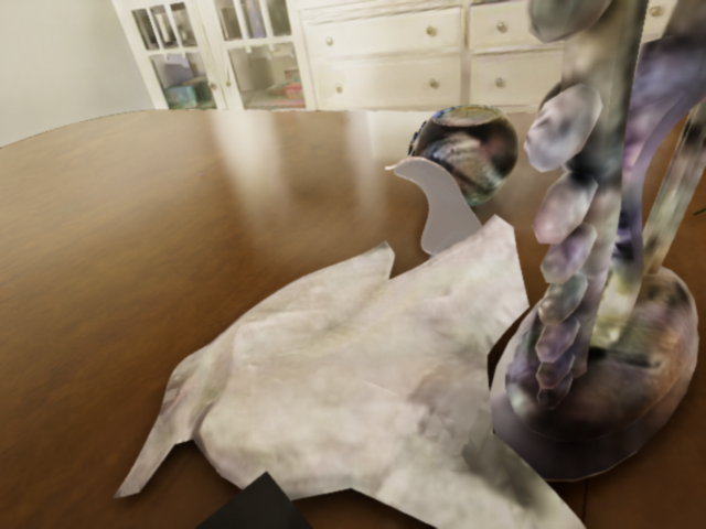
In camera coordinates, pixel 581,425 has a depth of twelve centimetres.
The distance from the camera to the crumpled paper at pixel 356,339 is fifteen centimetres.
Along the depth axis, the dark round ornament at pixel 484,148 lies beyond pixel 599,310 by nine centimetres.
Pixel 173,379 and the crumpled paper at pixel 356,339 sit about nine centimetres from each other.
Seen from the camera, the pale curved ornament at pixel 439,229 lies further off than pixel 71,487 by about six centimetres.
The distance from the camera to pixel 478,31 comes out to one hundred forty-seven centimetres.
